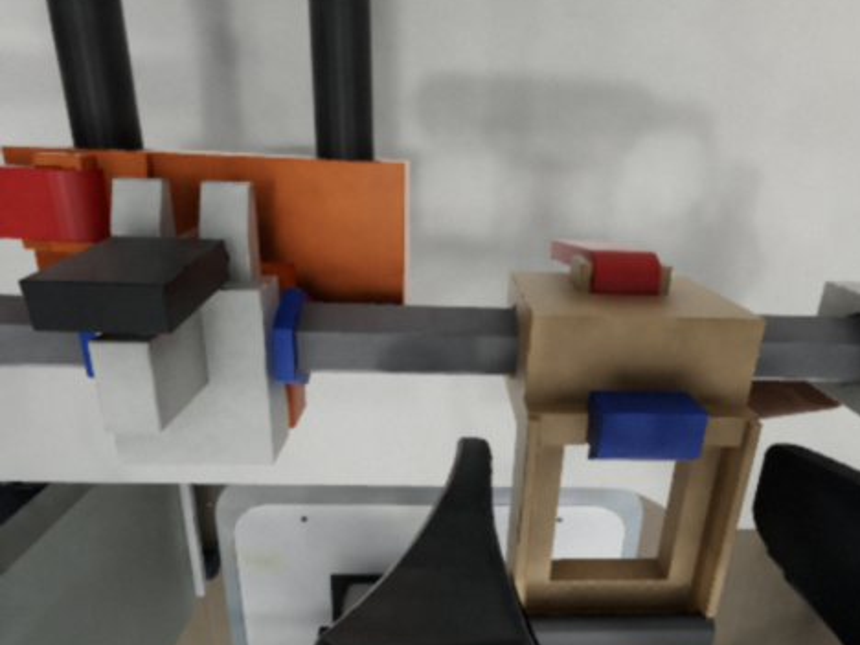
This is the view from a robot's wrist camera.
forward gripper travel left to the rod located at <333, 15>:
3 centimetres
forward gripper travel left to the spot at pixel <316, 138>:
4 centimetres
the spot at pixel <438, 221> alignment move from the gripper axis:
Left 4 centimetres, up 4 centimetres
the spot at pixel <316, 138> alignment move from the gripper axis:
Left 7 centimetres, up 8 centimetres
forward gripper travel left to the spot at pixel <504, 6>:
12 centimetres
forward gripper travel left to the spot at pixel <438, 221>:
12 centimetres
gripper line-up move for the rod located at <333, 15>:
Left 7 centimetres, up 10 centimetres
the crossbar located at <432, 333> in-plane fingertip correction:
Left 4 centimetres, up 3 centimetres
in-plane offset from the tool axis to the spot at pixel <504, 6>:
Left 2 centimetres, up 13 centimetres
